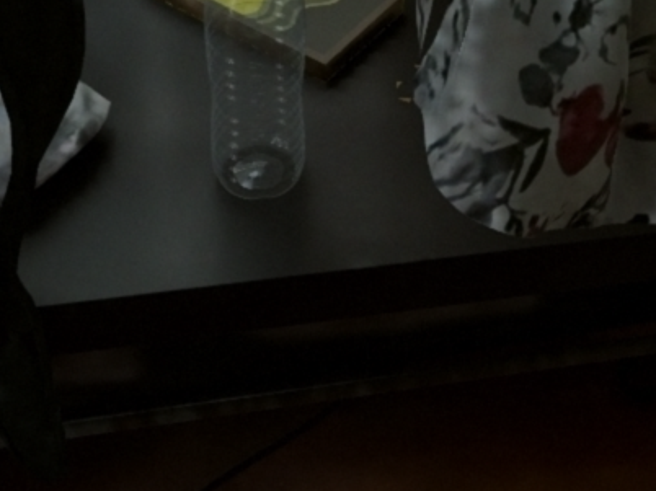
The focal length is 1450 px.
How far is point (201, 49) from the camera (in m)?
1.068
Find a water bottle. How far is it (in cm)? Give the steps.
Position in the image: (240, 53)
Opposite edges: (209, 79), (303, 79)
Span in pixels = 303 - 209 = 94 px
Physical span: about 5.8 cm
Depth = focal length * physical span / span in pixels = 1450 * 5.8 / 94 = 89.5 cm
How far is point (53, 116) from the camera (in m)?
0.740
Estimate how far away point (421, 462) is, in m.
1.338
